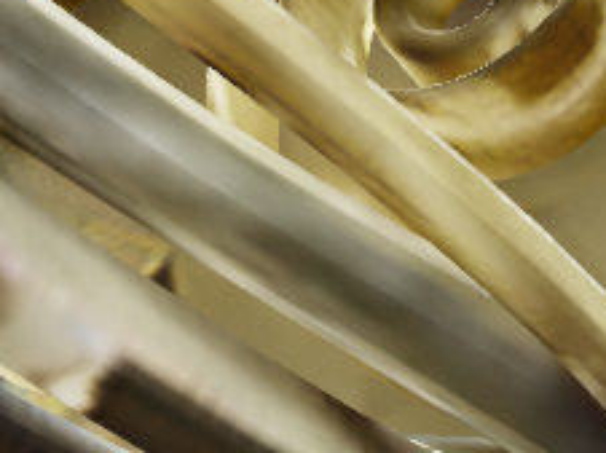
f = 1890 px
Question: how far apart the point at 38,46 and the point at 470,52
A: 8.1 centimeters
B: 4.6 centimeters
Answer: A

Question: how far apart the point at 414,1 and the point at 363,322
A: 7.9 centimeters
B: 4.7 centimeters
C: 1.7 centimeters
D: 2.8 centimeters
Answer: A

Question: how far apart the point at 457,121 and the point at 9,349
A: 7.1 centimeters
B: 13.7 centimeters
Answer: A

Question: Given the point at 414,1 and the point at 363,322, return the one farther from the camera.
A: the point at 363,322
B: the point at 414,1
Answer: B

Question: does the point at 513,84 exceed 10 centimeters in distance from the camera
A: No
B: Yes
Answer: B

